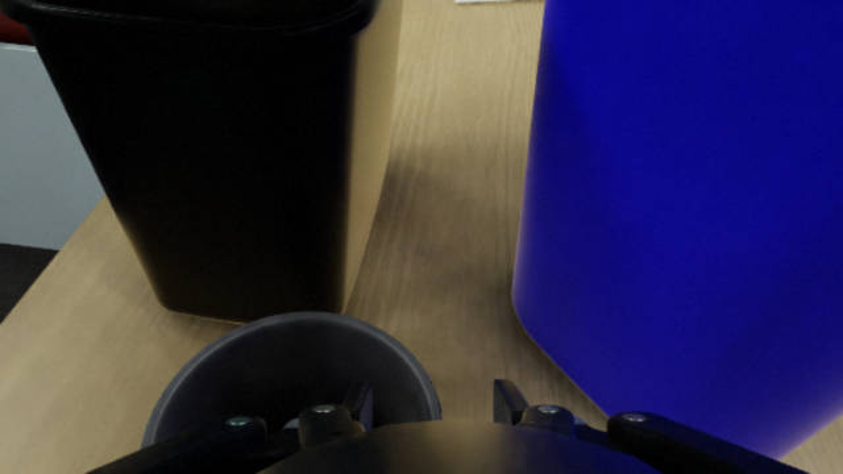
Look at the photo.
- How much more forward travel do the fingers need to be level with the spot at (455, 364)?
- Still 96 mm.
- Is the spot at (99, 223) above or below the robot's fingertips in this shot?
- In the shot, the spot at (99, 223) is above the robot's fingertips.
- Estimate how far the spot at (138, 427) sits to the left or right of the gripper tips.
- For the spot at (138, 427): 124 mm to the left.
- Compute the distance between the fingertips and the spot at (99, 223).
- approx 251 mm
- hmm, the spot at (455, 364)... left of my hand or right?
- Should be right.
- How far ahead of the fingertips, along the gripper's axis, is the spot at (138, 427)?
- About 63 mm along the axis.
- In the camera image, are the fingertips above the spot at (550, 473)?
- Yes.
